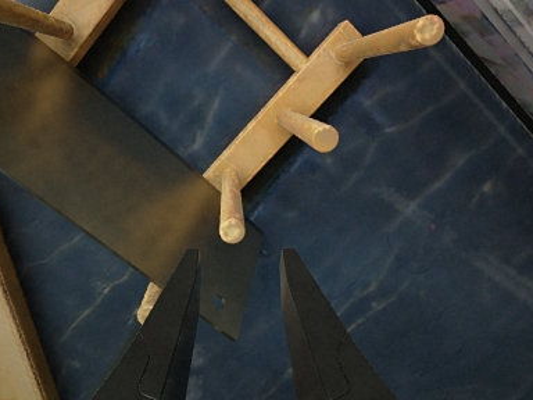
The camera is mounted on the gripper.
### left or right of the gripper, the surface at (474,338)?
right

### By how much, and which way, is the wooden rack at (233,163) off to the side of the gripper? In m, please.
0.002 to the left

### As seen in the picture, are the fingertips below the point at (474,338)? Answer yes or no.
no

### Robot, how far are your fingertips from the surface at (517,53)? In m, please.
0.176

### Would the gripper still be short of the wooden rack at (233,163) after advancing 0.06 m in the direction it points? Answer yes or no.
yes

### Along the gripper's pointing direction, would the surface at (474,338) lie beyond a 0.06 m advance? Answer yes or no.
no

